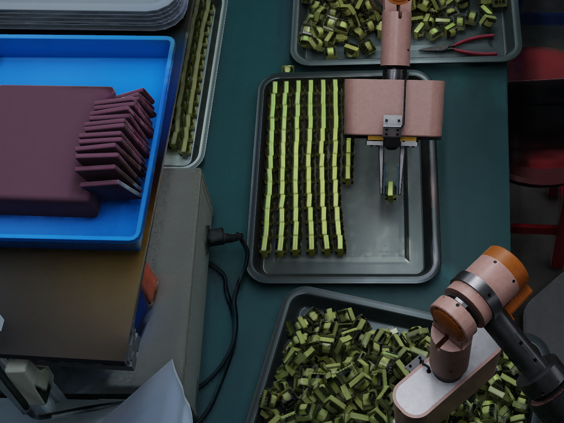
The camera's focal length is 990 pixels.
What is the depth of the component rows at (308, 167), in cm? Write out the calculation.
Real span: about 12.0 cm
Opposite edges: (264, 165), (340, 170)
Apparent span = sqrt((340 - 264)^2 + (170 - 165)^2) = 76 px
Depth = focal length * real span / apparent span = 990 * 12.0 / 76 = 156.3 cm
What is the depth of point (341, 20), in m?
1.680
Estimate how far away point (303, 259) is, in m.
1.502
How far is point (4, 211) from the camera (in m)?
1.121
